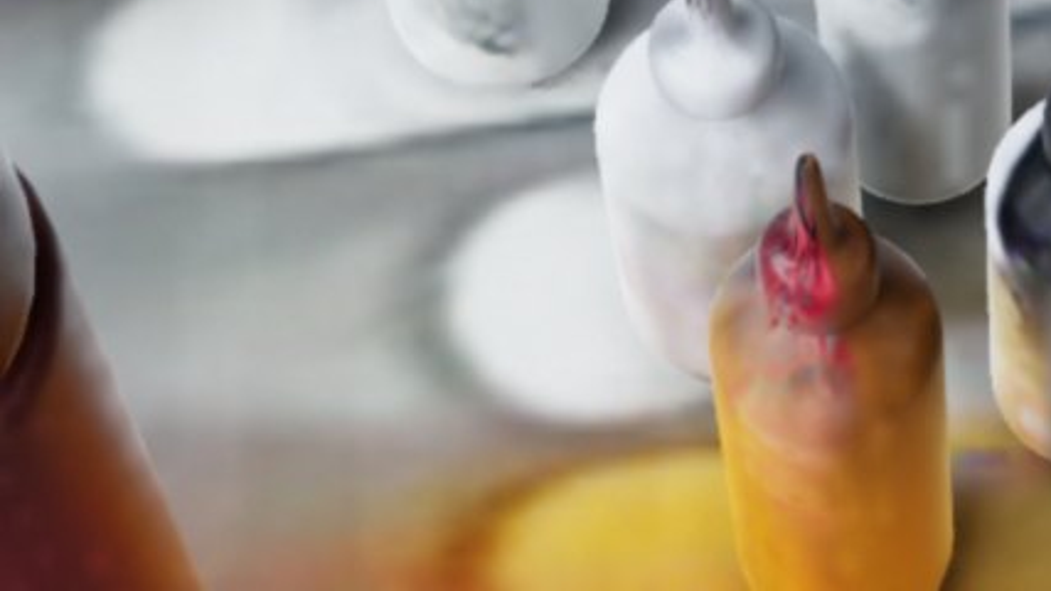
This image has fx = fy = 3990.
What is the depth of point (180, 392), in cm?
84.7
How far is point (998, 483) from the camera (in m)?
0.824
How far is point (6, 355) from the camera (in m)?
0.600
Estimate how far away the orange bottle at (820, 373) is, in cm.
73.6
